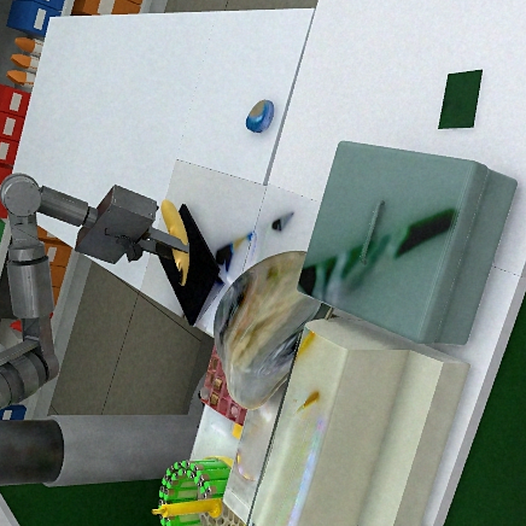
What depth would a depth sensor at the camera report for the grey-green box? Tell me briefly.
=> Somewhere near 0.792 m.
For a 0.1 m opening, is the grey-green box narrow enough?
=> no
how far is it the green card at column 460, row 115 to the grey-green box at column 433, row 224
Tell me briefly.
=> Roughly 0.204 m.
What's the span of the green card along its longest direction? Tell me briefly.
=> It measures roughly 0.078 m.
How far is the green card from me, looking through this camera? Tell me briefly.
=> 0.904 m.
